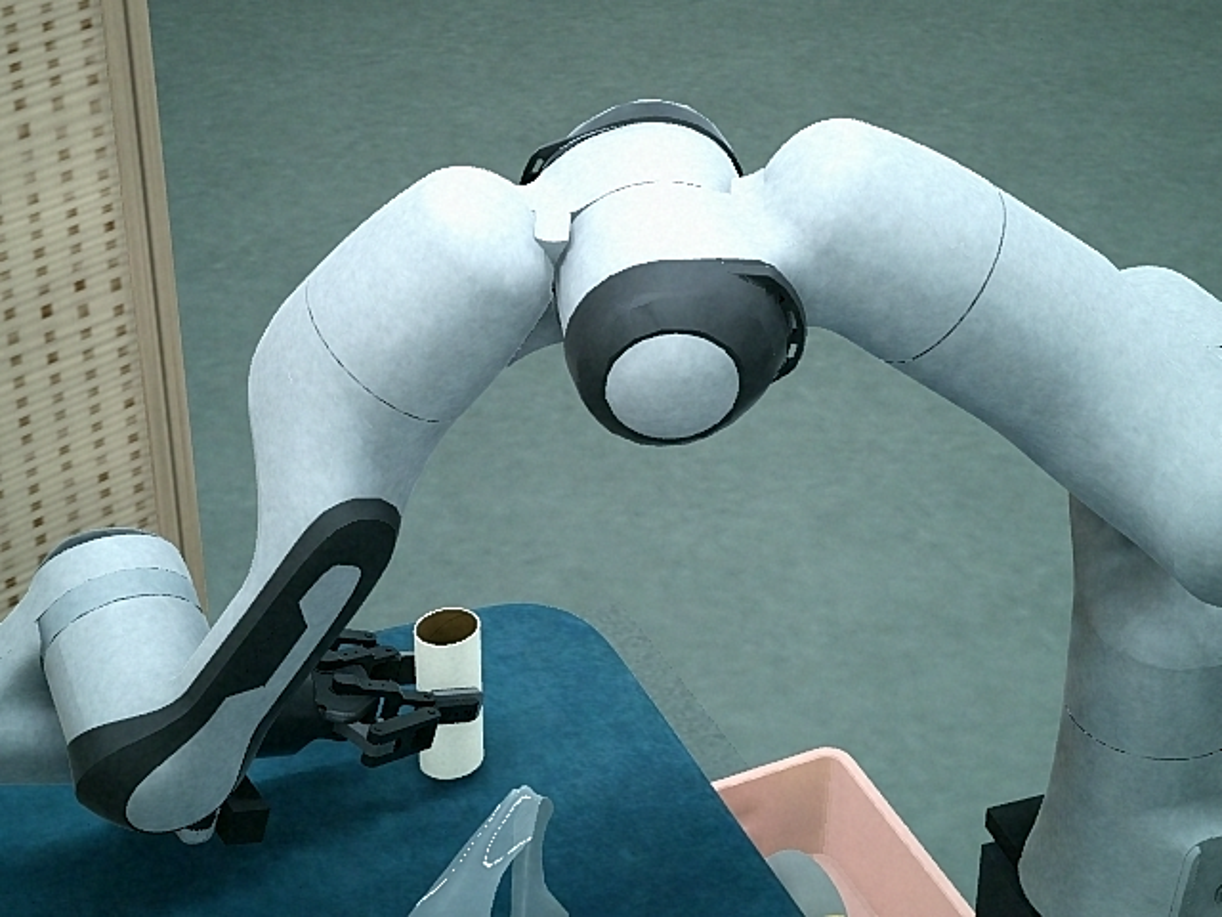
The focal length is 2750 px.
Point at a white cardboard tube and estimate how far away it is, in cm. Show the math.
Position in the image: (436, 661)
Edge pixels: (447, 607), (447, 689)
Apparent size = 689 − 607 = 82 px
Real size ≈ 5.5 cm
Depth = focal length × real size / apparent size = 2750 × 5.5 / 82 = 184.5 cm
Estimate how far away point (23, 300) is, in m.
2.308
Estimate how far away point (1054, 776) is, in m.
1.679
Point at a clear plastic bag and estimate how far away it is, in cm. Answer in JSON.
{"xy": [495, 837], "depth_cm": 141.8}
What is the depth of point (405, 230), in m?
1.406
